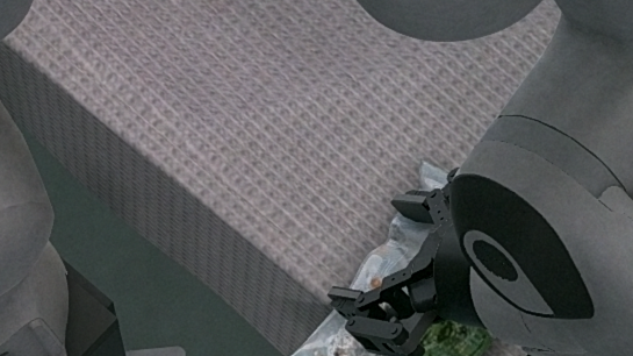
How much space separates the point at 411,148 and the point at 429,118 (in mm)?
26

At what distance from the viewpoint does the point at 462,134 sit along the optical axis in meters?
1.88

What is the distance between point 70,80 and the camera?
1.90 metres

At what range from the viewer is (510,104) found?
5.155ft

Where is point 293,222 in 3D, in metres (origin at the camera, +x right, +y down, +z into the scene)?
(-0.016, 0.030, 1.860)

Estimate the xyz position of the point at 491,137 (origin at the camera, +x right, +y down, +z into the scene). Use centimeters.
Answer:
(10.0, -2.3, 155.7)

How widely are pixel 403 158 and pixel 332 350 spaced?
0.15m

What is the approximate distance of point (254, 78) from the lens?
1901mm

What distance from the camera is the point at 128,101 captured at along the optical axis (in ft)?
6.22

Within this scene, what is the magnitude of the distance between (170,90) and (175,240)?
0.423 feet

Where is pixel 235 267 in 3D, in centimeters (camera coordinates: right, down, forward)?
(-5.7, 6.2, 192.0)

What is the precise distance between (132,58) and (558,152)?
465mm

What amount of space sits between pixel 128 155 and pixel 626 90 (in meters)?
0.47

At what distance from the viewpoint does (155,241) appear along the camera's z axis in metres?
2.01

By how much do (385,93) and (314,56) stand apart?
2.24 inches

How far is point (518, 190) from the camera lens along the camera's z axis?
5.000 feet

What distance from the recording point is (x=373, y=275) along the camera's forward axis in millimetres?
1829

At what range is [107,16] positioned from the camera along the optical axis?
1921 millimetres
